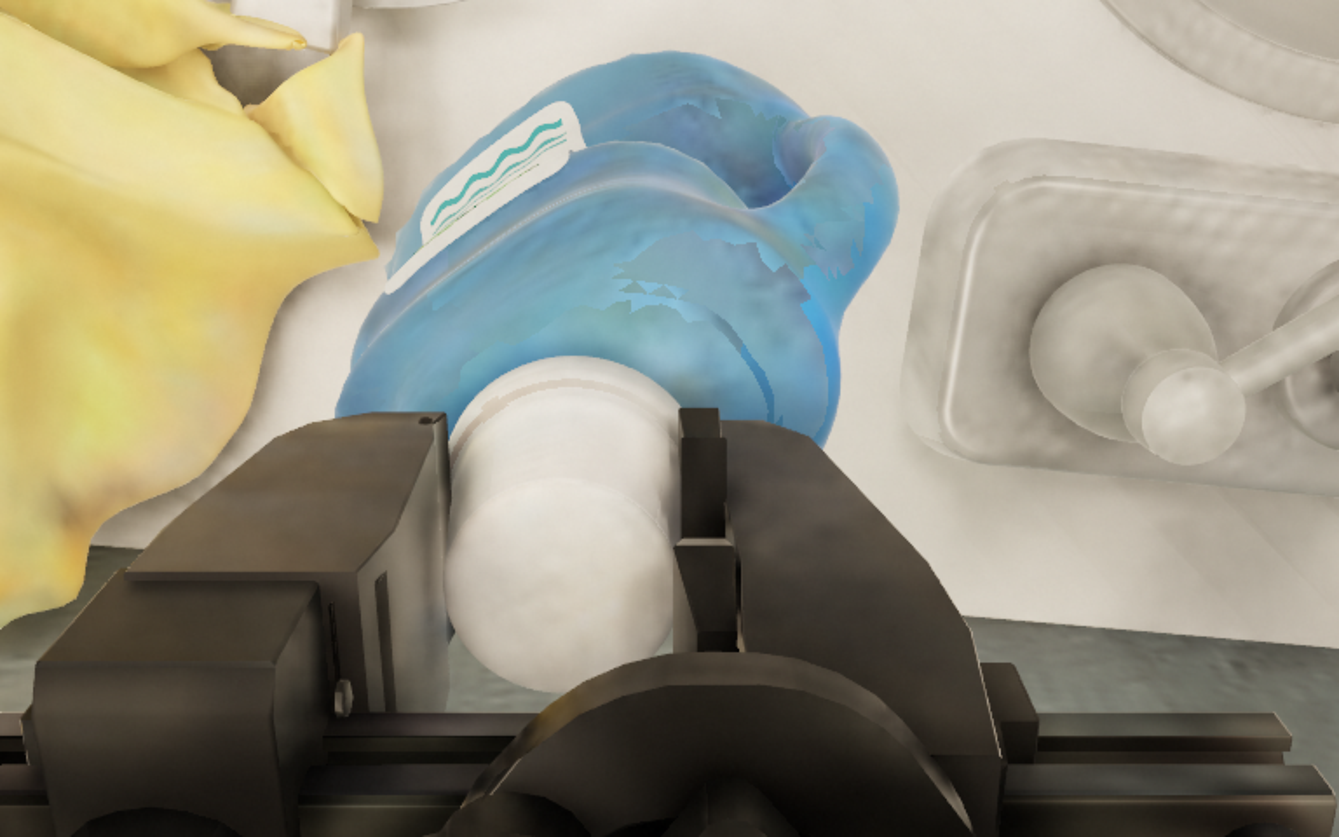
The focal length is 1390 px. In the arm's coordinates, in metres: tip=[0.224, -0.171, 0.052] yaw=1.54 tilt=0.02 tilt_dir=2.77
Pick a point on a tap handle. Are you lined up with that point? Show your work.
Tap handle: at (1156, 363)
Going straight down, the gripper lands at: (577, 511)
Gap right in the picture ≈ 0.082 m
Gap up in the picture ≈ -0.008 m, ignoring height (the point only appears above the landing spot because of the viewpoint)
Picture right, in the arm's axes = (cos(yaw), sin(yaw)) = (cos(1.54), sin(1.54)) = (0.031, 1.000)
Picture up, in the arm's axes = (-sin(yaw), cos(yaw)) = (-1.000, 0.031)
Move = gap right * picture right + gap up * picture up = 0.082 * (0.031, 1.000) + (-0.008) * (-1.000, 0.031) = (0.011, 0.082) m
Target = tip + move = (0.224, -0.171) + (0.011, 0.082) = (0.235, -0.089) m
Distance to move = sqrt(0.011^2 + 0.082^2) = 0.083 m
Lined up (within 0.02 m)? 0.083 >= 0.02, so no
